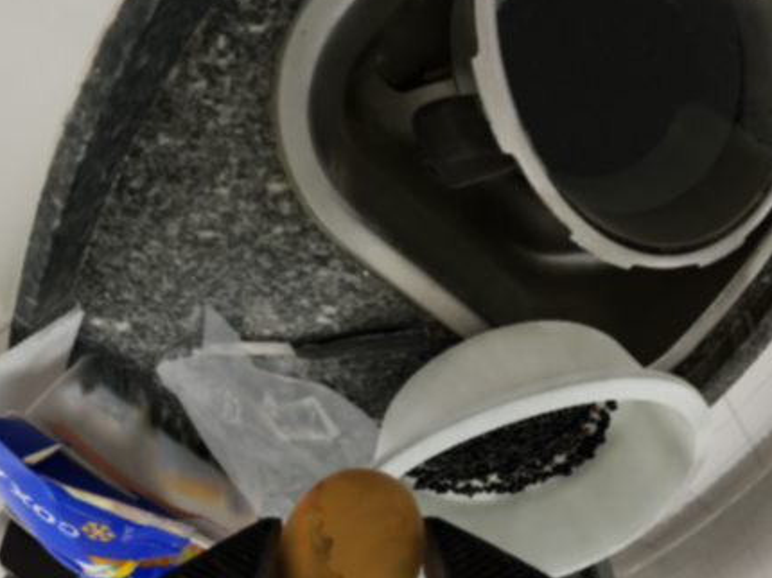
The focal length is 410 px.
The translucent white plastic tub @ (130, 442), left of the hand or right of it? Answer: left
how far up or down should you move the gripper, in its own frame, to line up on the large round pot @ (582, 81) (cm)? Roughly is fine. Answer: up: 18 cm
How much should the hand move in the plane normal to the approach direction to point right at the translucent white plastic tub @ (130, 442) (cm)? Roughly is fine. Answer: left: 16 cm, then down: 9 cm
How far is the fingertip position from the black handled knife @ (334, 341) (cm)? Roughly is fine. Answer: 16 cm
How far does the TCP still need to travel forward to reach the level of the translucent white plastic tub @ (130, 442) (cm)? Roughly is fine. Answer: 14 cm
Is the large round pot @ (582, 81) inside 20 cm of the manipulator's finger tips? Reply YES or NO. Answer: NO
